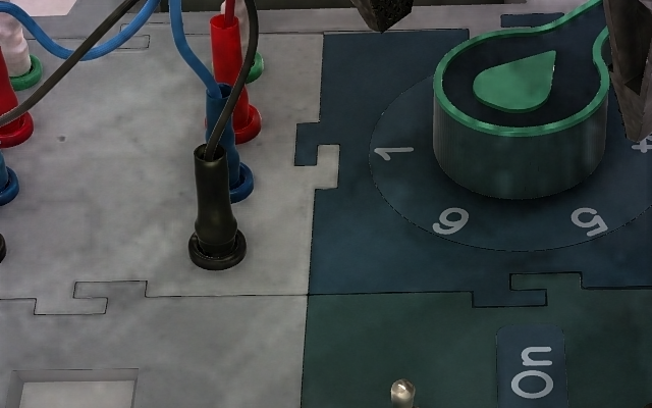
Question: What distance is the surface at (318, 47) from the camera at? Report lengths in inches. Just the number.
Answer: 24

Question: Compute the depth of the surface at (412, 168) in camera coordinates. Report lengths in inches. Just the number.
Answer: 22

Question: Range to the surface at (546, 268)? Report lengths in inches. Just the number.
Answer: 21

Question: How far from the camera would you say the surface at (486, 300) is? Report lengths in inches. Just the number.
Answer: 21

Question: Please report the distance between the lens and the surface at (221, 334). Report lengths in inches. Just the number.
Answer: 21

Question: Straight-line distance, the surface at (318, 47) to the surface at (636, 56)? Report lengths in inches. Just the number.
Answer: 5

